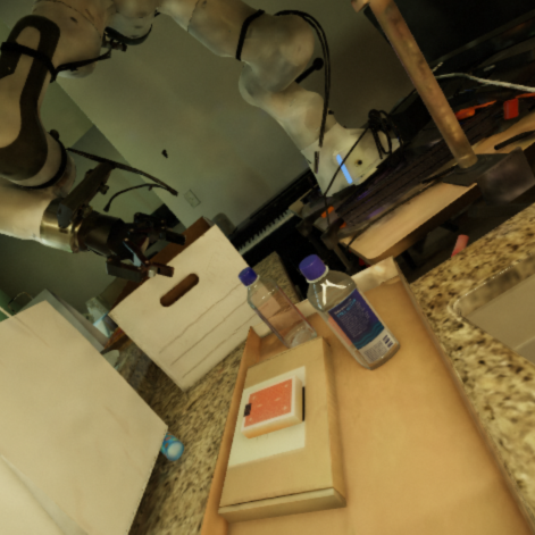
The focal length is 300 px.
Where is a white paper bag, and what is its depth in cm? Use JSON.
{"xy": [25, 428], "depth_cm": 37.6}
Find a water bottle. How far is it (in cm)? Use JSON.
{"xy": [367, 336], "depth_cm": 38.9}
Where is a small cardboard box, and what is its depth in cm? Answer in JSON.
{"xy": [273, 462], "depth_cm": 37.1}
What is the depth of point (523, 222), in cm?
44.1
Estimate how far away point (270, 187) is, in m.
2.202
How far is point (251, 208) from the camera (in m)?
2.246
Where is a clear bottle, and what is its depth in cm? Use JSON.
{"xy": [295, 323], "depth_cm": 52.2}
